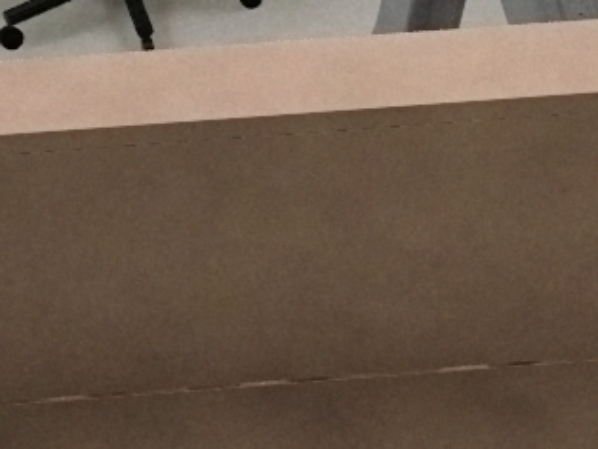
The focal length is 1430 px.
Let me check the distance from the point at (465, 69) to the point at (145, 54). (in millimetres)
143 mm.
From where this photo was taken, how far away is the point at (526, 137)? (in millimetres)
577 mm.
How far away from the viewer does the point at (267, 172) sit? (in millimetres)
587 mm.
The point at (37, 421) is how far from the camera? (in millimetres)
651 mm.
How far away does the point at (195, 290) sit from the point where this was shot? (in millimetres)
617 mm.
